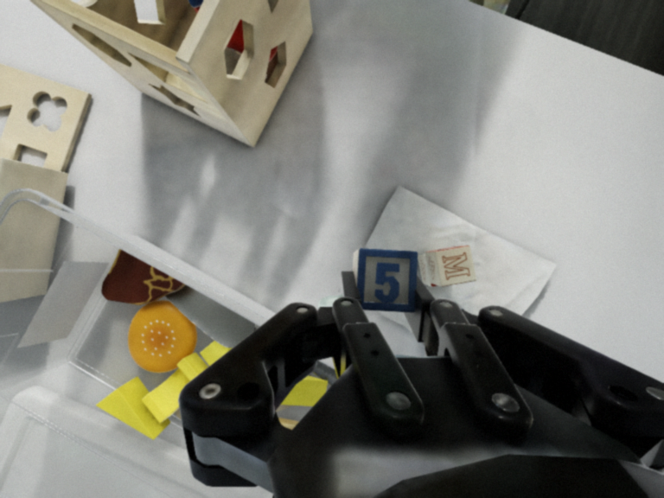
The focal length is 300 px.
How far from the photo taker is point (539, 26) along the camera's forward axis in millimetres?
1377

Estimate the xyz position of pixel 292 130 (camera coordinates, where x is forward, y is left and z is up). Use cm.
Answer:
(32.1, 4.2, 12.7)

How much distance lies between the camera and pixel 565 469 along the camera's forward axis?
0.116ft

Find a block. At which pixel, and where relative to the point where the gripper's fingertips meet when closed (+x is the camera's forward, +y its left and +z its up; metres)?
[394,271], offset (-0.026, -0.005, 0.012)

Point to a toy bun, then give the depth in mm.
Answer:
[156, 327], 298 mm

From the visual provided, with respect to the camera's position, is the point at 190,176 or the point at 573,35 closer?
the point at 190,176

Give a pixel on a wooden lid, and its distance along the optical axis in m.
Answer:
(62, 143), 0.319 m

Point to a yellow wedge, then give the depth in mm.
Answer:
(134, 409), 287 mm

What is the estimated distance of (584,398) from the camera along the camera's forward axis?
0.283ft

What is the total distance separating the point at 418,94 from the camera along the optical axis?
12.54 inches

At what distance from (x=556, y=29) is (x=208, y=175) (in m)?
1.826

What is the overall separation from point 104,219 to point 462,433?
0.383 meters

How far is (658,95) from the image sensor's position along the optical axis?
313 mm

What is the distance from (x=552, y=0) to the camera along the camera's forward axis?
137.8cm

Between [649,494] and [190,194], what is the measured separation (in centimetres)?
35.4

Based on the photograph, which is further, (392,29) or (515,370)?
(392,29)

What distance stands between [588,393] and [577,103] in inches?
13.94

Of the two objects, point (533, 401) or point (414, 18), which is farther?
point (414, 18)

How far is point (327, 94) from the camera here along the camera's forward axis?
0.321 meters

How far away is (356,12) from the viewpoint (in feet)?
1.055

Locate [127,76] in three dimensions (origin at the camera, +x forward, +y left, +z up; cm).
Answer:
(28.5, 19.5, 16.5)
